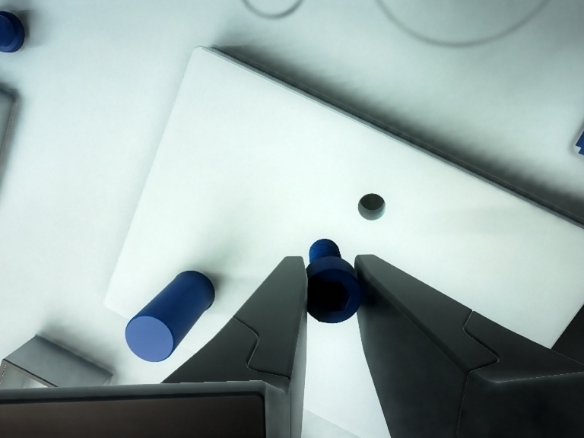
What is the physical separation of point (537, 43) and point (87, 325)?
0.201m

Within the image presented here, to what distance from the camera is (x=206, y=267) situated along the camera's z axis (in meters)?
0.174

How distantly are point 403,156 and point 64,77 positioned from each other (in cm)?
12.8

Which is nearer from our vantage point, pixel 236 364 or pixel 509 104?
pixel 236 364

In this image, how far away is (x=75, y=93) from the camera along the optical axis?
18.0 cm

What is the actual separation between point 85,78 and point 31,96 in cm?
2.4

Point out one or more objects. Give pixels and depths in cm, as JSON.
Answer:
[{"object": "small blue bolt", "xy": [332, 295], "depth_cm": 10.5}, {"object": "smooth blue cylinder", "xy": [166, 309], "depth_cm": 14.7}]

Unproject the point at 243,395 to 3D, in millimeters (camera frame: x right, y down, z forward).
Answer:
(-3, 12, 33)

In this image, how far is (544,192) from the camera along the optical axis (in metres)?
0.162

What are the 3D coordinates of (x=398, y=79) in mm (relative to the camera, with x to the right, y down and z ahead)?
(35, -47, 160)

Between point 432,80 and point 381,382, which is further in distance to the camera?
point 432,80

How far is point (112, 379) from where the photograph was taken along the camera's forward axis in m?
0.211

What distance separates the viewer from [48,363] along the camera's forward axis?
20.0cm

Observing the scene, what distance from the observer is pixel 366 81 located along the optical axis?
0.531ft

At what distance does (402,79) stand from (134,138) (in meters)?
0.100

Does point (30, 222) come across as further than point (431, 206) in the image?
Yes

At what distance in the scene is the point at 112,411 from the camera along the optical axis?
0.033m

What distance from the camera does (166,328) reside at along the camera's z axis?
14.2cm
